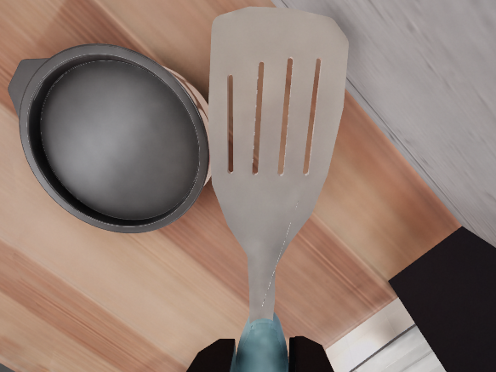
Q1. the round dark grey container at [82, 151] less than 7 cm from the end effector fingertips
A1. no

